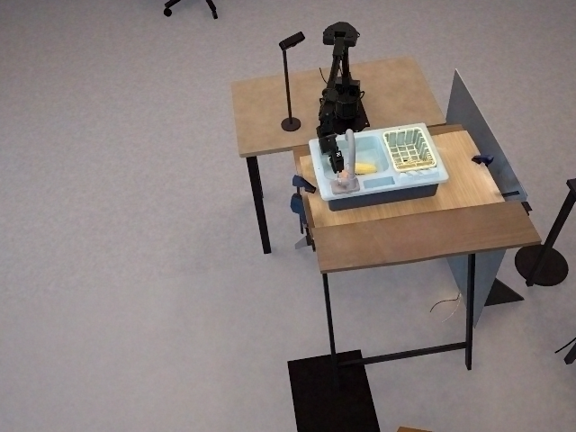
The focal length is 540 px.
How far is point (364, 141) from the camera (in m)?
1.780
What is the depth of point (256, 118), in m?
2.100
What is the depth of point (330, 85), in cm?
163.2
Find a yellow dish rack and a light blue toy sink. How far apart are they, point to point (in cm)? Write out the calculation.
Yellow dish rack: pixel (418, 165), depth: about 167.5 cm
Light blue toy sink: pixel (387, 186), depth: about 162.0 cm
Gap in the image plane: about 12.8 cm
Depth gap = 167.5 - 162.0 = 5.5 cm
Total distance = sqrt(gap in the image plane^2 + depth gap^2) = sqrt(12.8^2 + 5.5^2) = 13.9 cm
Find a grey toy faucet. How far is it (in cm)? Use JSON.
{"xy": [351, 184], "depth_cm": 159.6}
